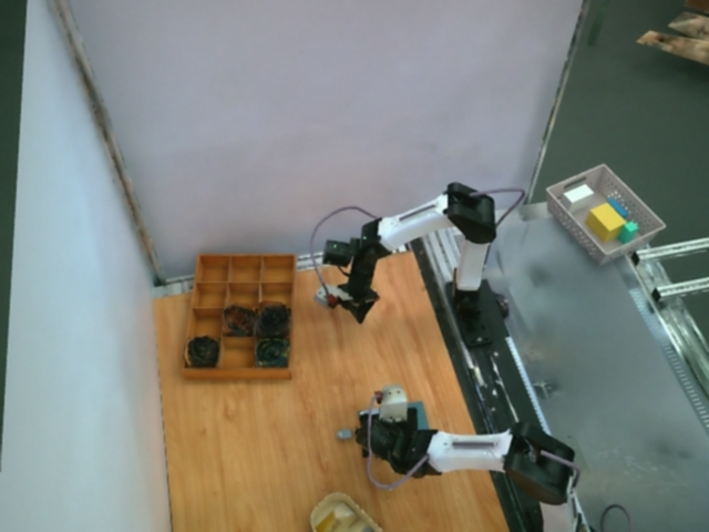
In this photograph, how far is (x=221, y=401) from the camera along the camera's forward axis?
173.2 cm

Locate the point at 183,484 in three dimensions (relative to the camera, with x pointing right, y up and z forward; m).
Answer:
(-0.379, -0.485, 1.614)

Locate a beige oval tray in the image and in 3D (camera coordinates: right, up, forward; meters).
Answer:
(365, 521), at (0.023, -0.549, 1.566)

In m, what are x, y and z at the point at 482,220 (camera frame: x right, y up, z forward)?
(0.270, 0.097, 1.535)

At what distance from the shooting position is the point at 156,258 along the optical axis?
1873 mm

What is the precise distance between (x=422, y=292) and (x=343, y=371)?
1.030 feet

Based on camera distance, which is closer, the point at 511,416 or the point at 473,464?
the point at 473,464

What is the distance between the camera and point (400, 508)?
62.59 inches

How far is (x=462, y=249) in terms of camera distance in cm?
165.5

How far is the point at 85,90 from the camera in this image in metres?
1.42

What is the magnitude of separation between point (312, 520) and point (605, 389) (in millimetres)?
766

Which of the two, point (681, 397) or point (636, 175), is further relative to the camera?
point (636, 175)

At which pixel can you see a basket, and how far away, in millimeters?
(581,237), 1984 millimeters

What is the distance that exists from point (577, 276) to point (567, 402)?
381mm

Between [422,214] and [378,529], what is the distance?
67.0 centimetres

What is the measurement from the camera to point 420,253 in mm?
2017

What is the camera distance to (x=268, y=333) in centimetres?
176.6

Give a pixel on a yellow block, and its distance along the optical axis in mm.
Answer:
(605, 217), 2002 mm

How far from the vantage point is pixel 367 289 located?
1733 mm
